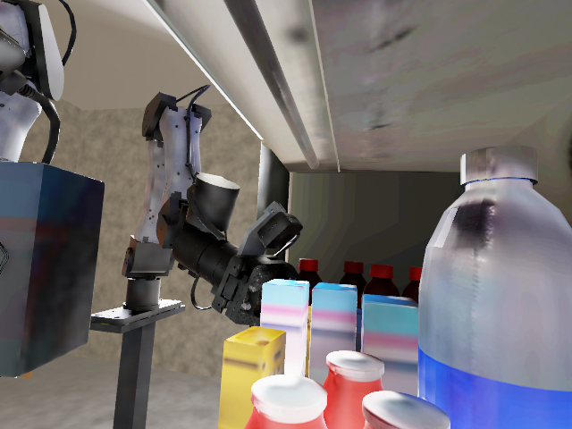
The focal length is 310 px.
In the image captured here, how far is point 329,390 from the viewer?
0.149 m

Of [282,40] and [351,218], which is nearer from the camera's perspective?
[282,40]

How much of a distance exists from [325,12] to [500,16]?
94 mm

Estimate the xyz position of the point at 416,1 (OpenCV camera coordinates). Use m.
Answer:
(0.068, -0.110, 0.162)

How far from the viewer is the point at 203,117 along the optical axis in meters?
0.571

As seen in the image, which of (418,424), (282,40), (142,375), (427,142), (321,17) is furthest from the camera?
(142,375)

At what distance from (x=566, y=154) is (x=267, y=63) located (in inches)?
10.97

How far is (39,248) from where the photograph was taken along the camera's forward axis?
120 millimetres

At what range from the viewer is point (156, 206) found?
23.75 inches

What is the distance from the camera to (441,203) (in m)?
0.482

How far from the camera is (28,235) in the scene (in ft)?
0.385

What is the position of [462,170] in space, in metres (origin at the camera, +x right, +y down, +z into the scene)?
(0.085, -0.021, 0.151)

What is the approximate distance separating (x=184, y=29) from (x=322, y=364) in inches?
10.37

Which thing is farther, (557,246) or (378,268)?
(378,268)

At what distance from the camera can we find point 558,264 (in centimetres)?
11.3

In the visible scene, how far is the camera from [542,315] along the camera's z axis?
4.30 inches

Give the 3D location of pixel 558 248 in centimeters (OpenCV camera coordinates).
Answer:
(10.0, 1.2, 11.5)

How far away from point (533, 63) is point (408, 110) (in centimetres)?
9.3

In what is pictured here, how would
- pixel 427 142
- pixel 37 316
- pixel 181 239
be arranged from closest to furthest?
pixel 37 316 < pixel 427 142 < pixel 181 239

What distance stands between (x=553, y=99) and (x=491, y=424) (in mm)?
261

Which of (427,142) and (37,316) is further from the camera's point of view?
(427,142)

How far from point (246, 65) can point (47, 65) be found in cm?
34.0

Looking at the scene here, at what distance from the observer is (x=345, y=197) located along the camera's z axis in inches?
20.38
